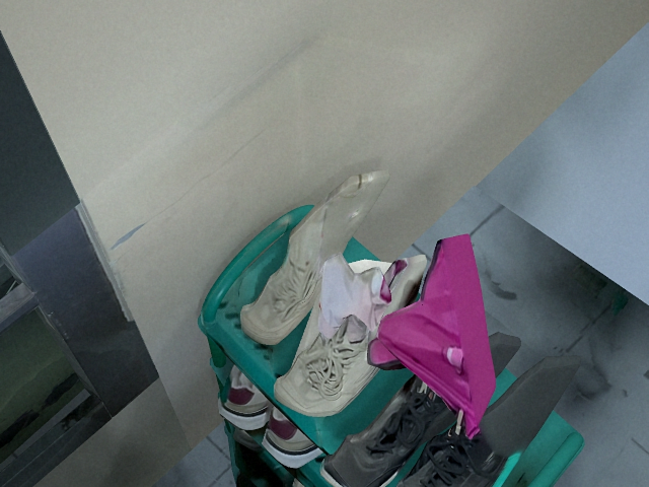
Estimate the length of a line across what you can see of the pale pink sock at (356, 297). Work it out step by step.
Real size ≈ 10.1 cm
Endpoints: (320, 293), (391, 302)
Size in the image = √((391 - 320)² + (302 - 293)²) = 72 px
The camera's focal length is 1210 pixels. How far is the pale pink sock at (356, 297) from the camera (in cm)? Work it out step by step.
Distance from the camera = focal length · real size / size in the image = 1210 · 10.1 / 72 = 169.7 cm
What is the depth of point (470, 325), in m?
1.647
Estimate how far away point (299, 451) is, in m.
1.853
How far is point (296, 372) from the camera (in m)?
1.705
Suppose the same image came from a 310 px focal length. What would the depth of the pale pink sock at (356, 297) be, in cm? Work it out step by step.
Distance from the camera = focal length · real size / size in the image = 310 · 10.1 / 72 = 43.5 cm
